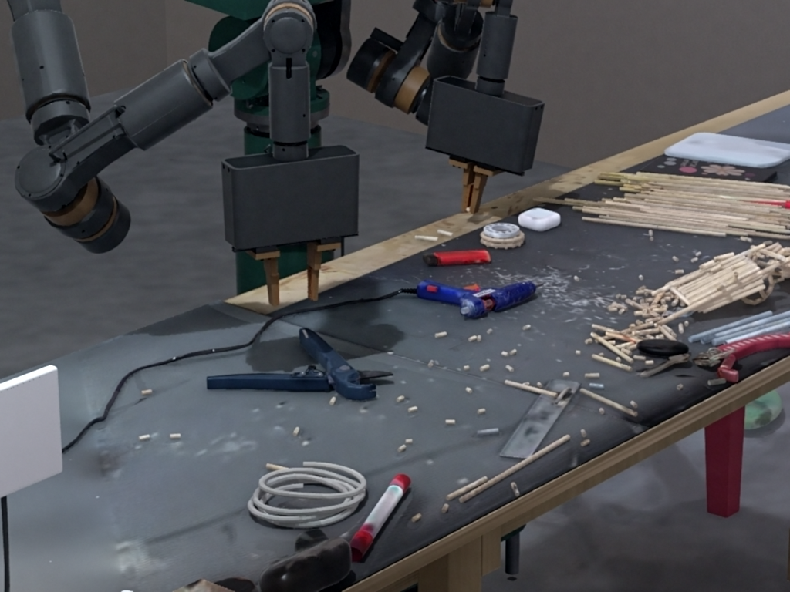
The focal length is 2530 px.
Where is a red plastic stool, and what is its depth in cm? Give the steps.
Pixel: (720, 504)
Edge pixels: (705, 459), (742, 462)
Span in the image = sqrt((742 - 705)**2 + (462 - 459)**2) = 37 px
Actual span ~ 6.0 cm
Distance from the camera = focal length * actual span / span in the image = 2530 * 6.0 / 37 = 410.3 cm
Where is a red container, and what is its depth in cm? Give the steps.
Pixel: (445, 257)
Edge pixels: (422, 259), (489, 255)
Span in the image = sqrt((489 - 422)**2 + (259 - 255)**2) = 67 px
Actual span ~ 8.2 cm
Distance from the camera = focal length * actual span / span in the image = 2530 * 8.2 / 67 = 309.6 cm
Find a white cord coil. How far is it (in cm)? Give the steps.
Pixel: (296, 475)
Edge pixels: (253, 494), (364, 494)
Span in the image = 364 - 253 = 111 px
Actual span ~ 10.6 cm
Distance from the camera = focal length * actual span / span in the image = 2530 * 10.6 / 111 = 241.6 cm
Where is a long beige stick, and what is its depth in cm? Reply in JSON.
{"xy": [508, 473], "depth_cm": 246.0}
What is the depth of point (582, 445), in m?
2.53
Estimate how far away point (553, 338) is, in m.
2.83
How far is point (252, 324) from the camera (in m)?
2.88
